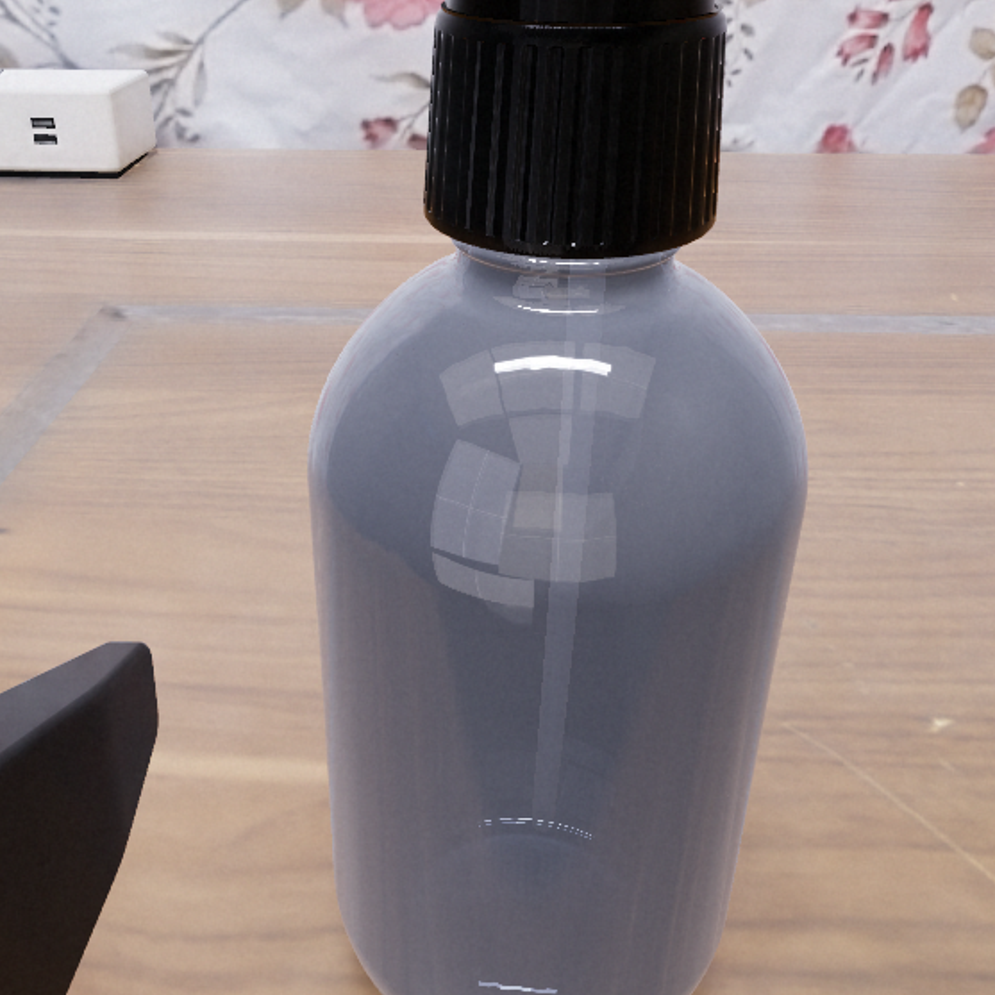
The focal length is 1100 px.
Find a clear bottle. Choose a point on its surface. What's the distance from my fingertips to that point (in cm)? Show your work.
Where the fingertips would meet: at (577, 694), depth ≈ 11.1 cm
Clear bottle: at (520, 699), depth ≈ 12.0 cm
Forward = object depth - fingertip depth = 12.0 - 11.1 = 0.9 cm
Right of the fingertips ≈ -0.5 cm
Down from the fingertips ≈ 0.2 cm
Straight-line distance = √(forward² + right² + down²) = √(0.9² + (-0.5)² + 0.2²) = 1.0 cm
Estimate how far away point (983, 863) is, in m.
0.197
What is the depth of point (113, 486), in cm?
31.6
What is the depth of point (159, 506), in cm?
30.6
